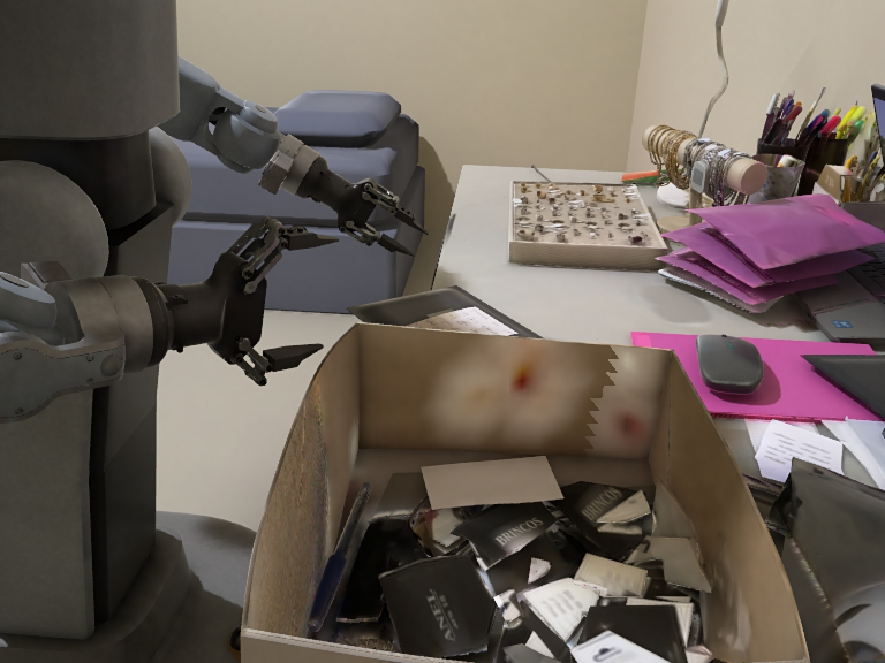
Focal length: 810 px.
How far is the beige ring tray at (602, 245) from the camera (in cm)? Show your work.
Physical size ≈ 19.3 cm
Edges: (509, 220), (657, 228)
Size in pixels = √((657 - 509)² + (228 - 220)²) = 148 px
Depth = focal length × physical size / size in pixels = 810 × 19.3 / 148 = 105.6 cm
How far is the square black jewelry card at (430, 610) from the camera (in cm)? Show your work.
Physical size ≈ 5.8 cm
Edges: (391, 622), (491, 593)
Size in pixels = √((491 - 391)² + (622 - 593)²) = 104 px
Depth = focal length × physical size / size in pixels = 810 × 5.8 / 104 = 45.2 cm
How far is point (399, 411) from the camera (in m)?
0.606
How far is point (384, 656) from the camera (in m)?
0.316
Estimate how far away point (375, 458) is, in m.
0.608
